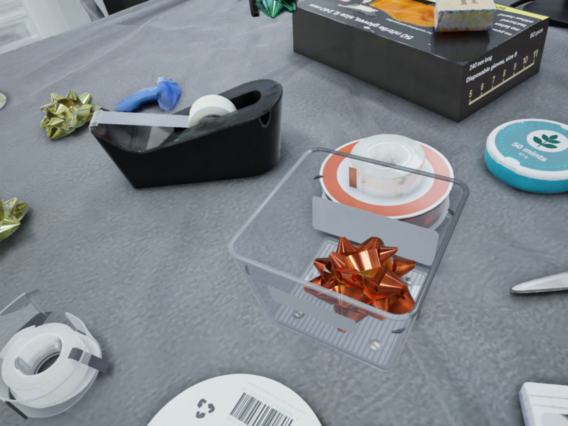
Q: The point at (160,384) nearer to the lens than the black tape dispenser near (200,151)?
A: Yes.
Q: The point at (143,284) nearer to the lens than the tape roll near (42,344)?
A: No.
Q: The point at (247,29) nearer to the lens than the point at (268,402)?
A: No.
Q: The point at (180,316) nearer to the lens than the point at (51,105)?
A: Yes.
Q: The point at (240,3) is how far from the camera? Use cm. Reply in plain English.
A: Looks like 72.9 cm.
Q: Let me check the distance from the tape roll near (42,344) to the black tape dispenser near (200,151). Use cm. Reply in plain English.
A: They're about 18.1 cm apart.
